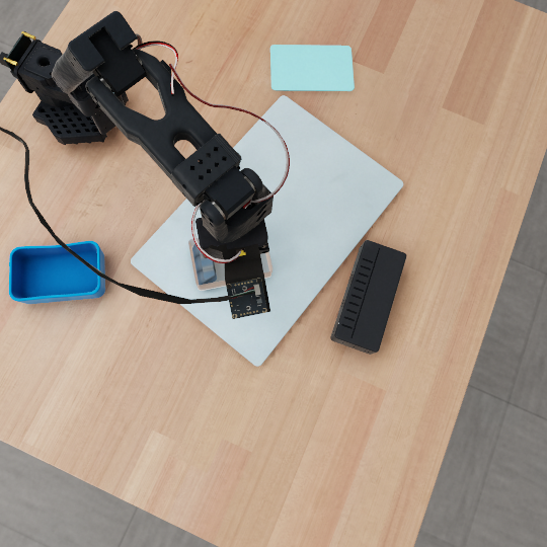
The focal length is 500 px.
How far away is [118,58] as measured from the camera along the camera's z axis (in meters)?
0.392

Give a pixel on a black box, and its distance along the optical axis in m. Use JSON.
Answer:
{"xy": [368, 328], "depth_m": 0.551}

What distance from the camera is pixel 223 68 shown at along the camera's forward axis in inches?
25.84

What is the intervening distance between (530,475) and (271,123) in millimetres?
1161

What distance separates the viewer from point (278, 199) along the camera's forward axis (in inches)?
24.00

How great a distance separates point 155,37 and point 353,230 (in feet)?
1.214

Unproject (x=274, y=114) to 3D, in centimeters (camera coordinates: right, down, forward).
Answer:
(0.1, -20.4, 63.8)

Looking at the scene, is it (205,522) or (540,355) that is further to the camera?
(540,355)

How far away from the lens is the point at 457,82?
0.673 m

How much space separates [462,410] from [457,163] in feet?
2.859

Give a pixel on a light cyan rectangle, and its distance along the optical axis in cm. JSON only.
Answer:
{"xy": [316, 76], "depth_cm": 65.9}

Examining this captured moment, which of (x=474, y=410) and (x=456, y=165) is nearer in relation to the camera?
(x=456, y=165)

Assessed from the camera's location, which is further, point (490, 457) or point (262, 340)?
point (490, 457)

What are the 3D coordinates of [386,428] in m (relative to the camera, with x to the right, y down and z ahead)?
(0.126, 0.173, 0.556)

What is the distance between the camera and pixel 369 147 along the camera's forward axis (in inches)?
25.23

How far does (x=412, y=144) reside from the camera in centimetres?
64.6

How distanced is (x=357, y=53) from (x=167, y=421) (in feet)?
1.745

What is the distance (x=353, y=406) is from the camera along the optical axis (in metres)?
0.559

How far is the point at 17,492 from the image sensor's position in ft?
3.909
